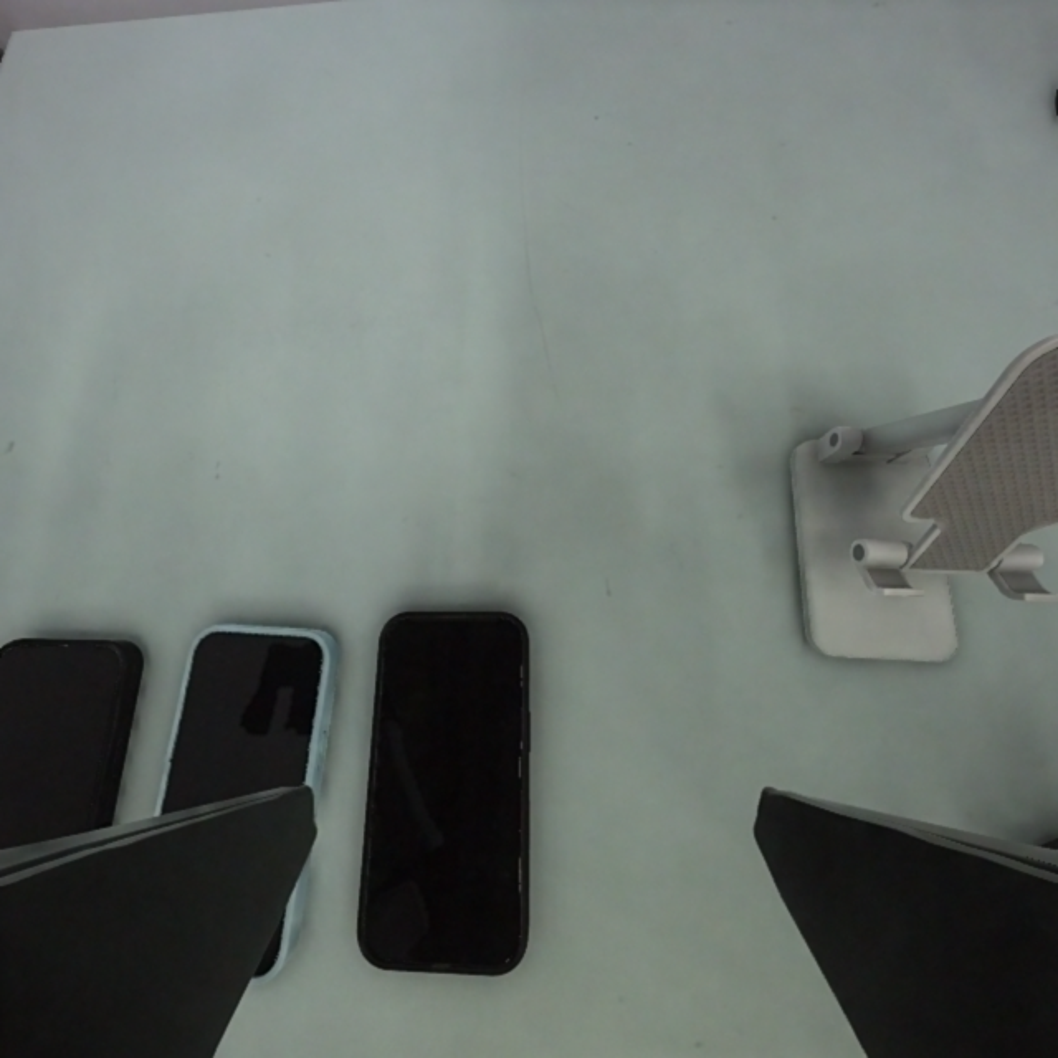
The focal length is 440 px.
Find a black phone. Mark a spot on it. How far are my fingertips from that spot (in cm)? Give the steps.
Where the fingertips would meet: at (535, 782), depth: about 8.0 cm
Black phone: at (445, 685), depth: about 21.2 cm
Forward = object depth - fingertip depth = 21.2 - 8.0 = 13.2 cm
Right of the fingertips: about -4.2 cm
Down from the fingertips: about 2.9 cm
Total distance = sqrt(forward^2 + right^2 + down^2) = sqrt(13.2^2 + (-4.2)^2 + 2.9^2) = 14.2 cm
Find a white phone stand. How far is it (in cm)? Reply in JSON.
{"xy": [863, 508], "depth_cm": 22.2}
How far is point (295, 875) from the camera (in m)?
0.076
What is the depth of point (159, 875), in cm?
4.9
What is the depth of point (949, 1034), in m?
0.046
